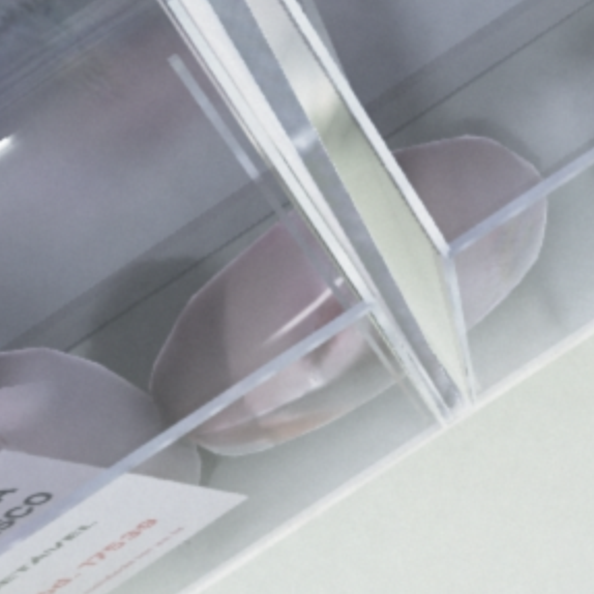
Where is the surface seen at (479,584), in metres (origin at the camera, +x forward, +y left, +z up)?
(0.357, -0.089, -0.138)

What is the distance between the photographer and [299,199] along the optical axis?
0.085 m

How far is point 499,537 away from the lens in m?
0.362

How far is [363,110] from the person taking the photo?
83 millimetres

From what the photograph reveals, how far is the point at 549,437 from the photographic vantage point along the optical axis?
0.372 m

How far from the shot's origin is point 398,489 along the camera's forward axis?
15.32 inches

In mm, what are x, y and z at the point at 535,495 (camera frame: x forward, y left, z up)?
(364, -121, -98)

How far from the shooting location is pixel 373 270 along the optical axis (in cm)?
14.3

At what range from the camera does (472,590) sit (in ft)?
1.171

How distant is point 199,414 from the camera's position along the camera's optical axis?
92 mm

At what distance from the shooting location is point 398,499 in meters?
0.387
